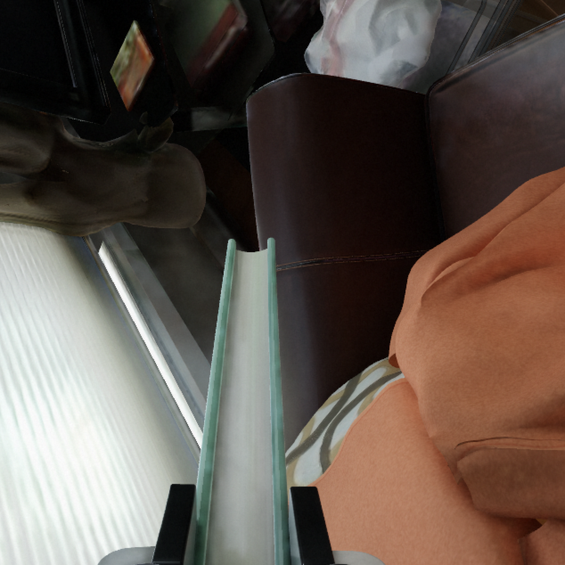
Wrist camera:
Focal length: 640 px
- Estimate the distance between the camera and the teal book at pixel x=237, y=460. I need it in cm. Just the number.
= 20
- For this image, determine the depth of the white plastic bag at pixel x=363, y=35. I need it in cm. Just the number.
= 107
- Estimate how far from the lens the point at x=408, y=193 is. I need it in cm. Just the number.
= 85
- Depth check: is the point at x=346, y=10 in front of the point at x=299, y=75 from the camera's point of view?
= Nope.
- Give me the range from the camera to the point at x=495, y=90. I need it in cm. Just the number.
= 78
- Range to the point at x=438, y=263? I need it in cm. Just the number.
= 55
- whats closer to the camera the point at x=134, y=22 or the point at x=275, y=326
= point at x=275, y=326
